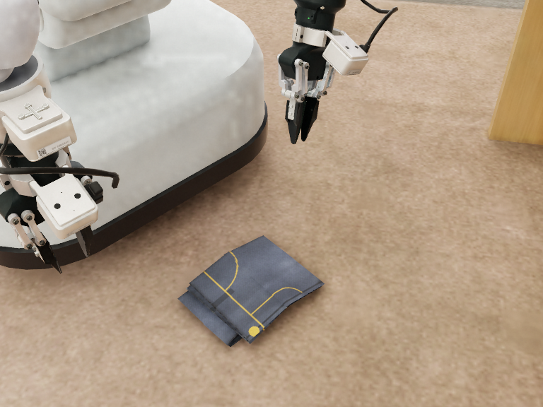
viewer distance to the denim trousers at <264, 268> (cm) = 98.0
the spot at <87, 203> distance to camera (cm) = 55.5
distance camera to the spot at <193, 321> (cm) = 95.0
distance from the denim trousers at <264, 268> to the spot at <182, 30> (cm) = 42.7
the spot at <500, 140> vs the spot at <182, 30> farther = spot at <500, 140>
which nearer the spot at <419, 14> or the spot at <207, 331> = spot at <207, 331>
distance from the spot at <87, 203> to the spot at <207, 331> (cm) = 43.6
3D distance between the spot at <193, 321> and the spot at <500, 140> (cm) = 74.0
